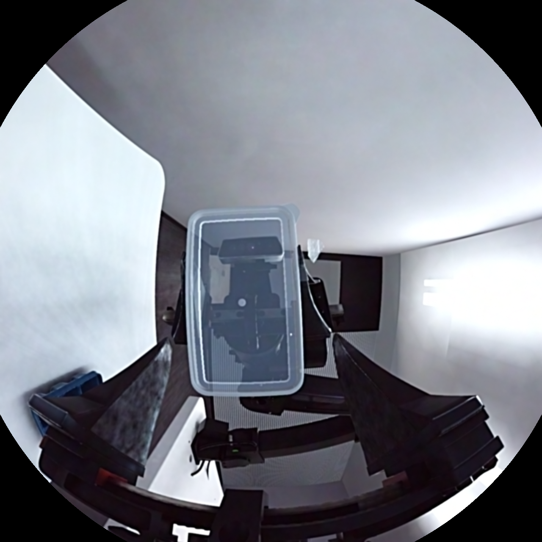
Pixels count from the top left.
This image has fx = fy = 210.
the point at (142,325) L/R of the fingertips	left
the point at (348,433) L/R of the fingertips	right
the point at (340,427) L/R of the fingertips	right
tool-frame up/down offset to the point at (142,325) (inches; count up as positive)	-6
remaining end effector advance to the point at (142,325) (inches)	8
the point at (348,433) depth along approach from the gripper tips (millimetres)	44
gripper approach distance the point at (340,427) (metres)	0.06
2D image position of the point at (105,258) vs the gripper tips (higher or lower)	higher
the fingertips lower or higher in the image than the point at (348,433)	higher
